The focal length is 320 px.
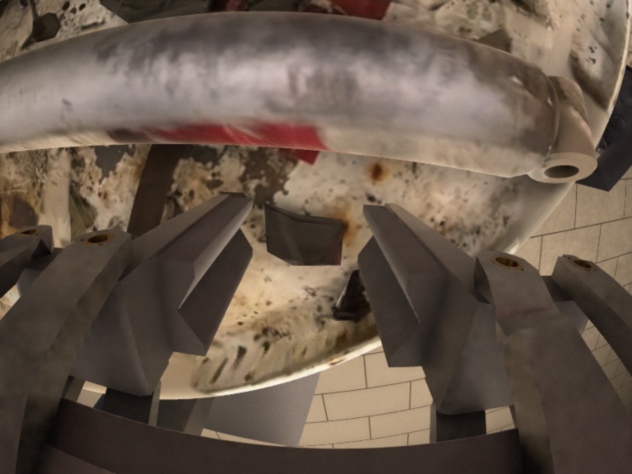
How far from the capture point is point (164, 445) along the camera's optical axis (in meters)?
0.02

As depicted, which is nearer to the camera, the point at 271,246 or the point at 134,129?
the point at 134,129

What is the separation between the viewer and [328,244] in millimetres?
115

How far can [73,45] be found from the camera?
6.3cm

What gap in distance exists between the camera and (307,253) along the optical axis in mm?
117

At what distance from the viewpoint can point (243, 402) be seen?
71.4 cm

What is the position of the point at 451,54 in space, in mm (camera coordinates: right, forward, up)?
(33, 63, 44)

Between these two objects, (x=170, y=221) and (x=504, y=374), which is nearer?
(x=504, y=374)

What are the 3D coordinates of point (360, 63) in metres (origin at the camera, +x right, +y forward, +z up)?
(0.010, 0.063, 0.039)

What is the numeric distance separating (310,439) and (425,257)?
62.44 inches

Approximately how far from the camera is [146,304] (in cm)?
4.8

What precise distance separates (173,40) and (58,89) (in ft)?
0.13

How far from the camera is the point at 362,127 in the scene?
0.07 metres

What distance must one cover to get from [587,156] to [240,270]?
0.11m

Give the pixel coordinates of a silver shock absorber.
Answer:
(429, 92)

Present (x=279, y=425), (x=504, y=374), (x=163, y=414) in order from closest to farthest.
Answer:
1. (x=504, y=374)
2. (x=163, y=414)
3. (x=279, y=425)

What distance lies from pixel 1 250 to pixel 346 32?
8.4 centimetres

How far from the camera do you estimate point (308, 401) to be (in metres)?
0.71

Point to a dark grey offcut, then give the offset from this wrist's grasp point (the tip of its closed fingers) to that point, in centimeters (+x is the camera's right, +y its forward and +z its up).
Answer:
(319, 242), offset (0.5, 0.6, -0.4)
